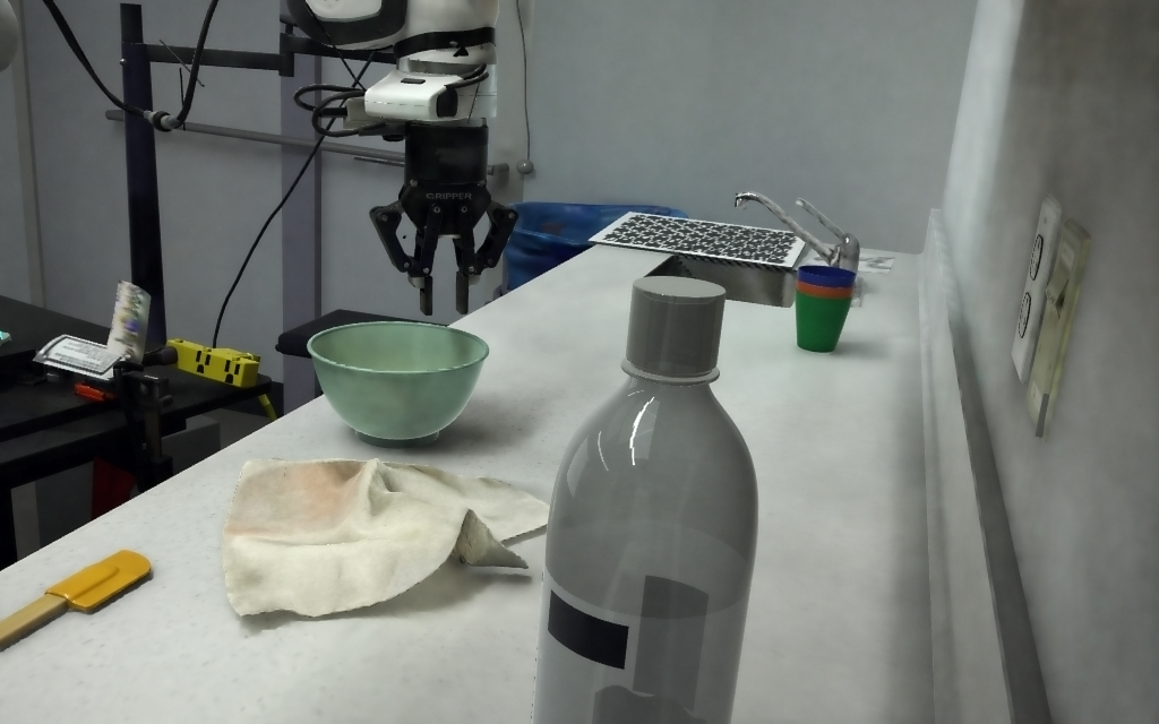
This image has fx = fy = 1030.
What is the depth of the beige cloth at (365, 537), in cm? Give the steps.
True span ≈ 21.1 cm
Edge pixels: (223, 536), (505, 539)
Span in pixels = √((505 − 223)² + (539 − 536)²) = 282 px
Depth = focal length × true span ÷ span in pixels = 1030 × 21.1 ÷ 282 = 77.1 cm
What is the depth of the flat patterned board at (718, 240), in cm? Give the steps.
True span ≈ 40.1 cm
Edge pixels: (607, 226), (801, 252)
Span in pixels = √((801 − 607)² + (252 − 226)²) = 196 px
Depth = focal length × true span ÷ span in pixels = 1030 × 40.1 ÷ 196 = 210.7 cm
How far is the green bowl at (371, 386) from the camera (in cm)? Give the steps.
True span ≈ 13.9 cm
Edge pixels: (320, 385), (476, 385)
Span in pixels = 476 − 320 = 156 px
Depth = focal length × true span ÷ span in pixels = 1030 × 13.9 ÷ 156 = 91.8 cm
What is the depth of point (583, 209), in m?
2.745
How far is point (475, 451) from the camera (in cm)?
96.0
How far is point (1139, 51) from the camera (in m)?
0.492
